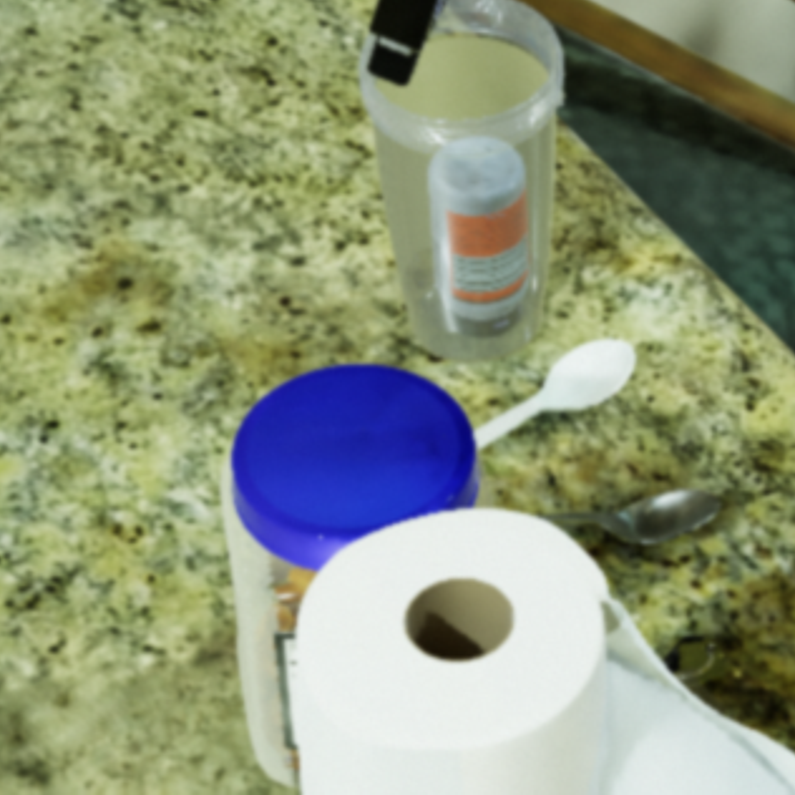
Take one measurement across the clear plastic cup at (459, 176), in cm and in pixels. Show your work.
True size ≈ 8.9 cm
Endpoints: (380, 176), (555, 176)
Size in the image = 555 - 380 = 175 px
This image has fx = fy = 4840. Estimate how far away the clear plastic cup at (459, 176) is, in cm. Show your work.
Distance = focal length * true size / size in the image = 4840 * 8.9 / 175 = 246.1 cm
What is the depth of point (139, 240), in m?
2.60
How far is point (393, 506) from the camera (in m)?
2.21
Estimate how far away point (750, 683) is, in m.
2.34
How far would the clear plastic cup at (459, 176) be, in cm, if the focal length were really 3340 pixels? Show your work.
Distance = focal length * true size / size in the image = 3340 * 8.9 / 175 = 169.9 cm
